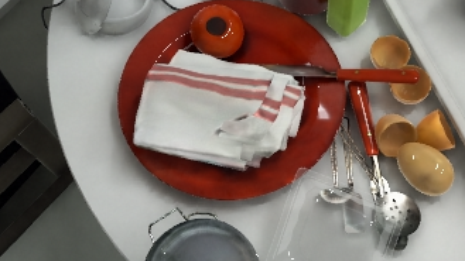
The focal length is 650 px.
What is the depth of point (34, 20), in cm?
173.9
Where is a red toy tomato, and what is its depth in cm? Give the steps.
Location: (221, 21)
Opposite edges: (198, 12), (236, 50)
Size in the image = √((236 - 198)² + (50 - 12)²) = 54 px
True size ≈ 6.3 cm
Distance from the camera = focal length × true size / size in the image = 650 × 6.3 / 54 = 75.8 cm
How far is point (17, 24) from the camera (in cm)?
173.5
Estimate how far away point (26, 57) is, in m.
1.68
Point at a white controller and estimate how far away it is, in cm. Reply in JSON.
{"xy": [91, 10], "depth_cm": 78.9}
